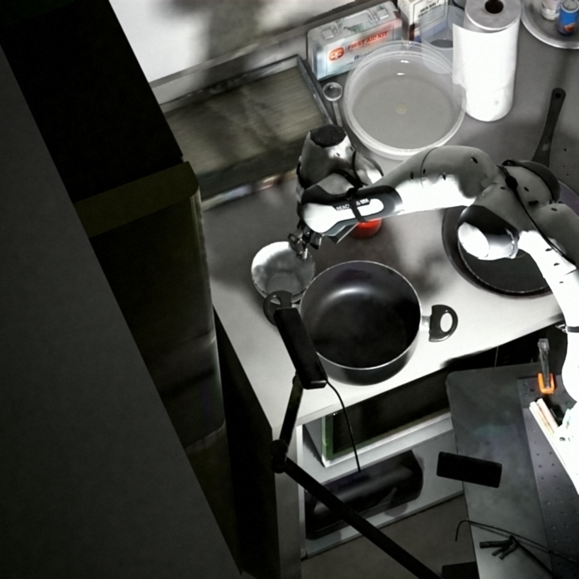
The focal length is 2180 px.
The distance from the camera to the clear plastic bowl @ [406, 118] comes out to 4.64m.
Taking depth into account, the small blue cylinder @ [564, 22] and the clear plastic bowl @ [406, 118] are 0.41m apart.
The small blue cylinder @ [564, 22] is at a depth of 4.71m.
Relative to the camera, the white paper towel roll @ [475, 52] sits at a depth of 4.48m.
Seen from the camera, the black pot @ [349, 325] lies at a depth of 4.42m.
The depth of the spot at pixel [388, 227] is 4.53m.
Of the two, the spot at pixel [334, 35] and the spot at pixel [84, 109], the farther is the spot at pixel [334, 35].
